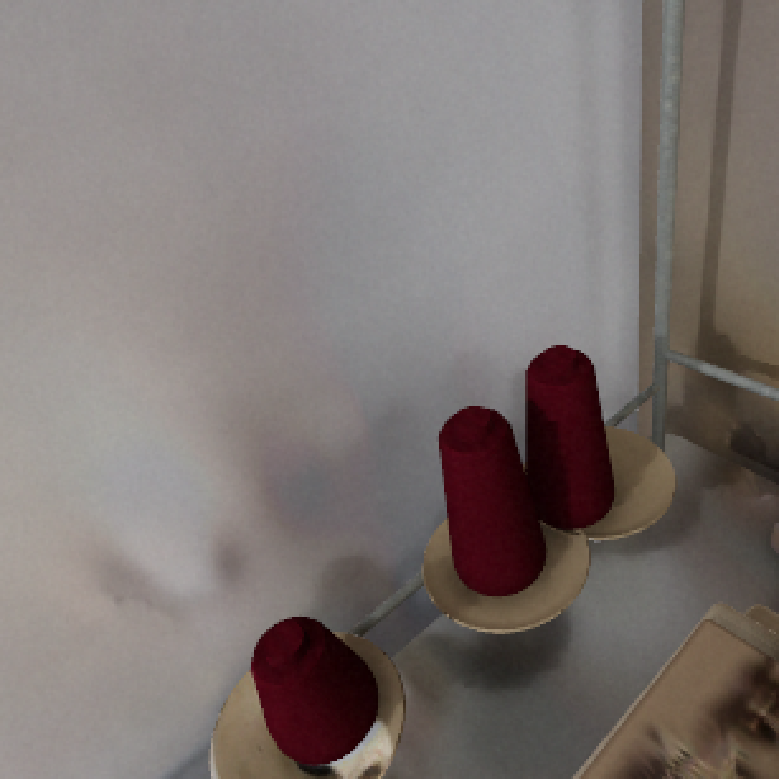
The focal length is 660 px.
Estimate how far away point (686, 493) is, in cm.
56.4
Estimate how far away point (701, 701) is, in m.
0.249
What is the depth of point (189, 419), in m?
0.368
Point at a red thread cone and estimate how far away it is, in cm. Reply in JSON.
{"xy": [328, 691], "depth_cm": 32.0}
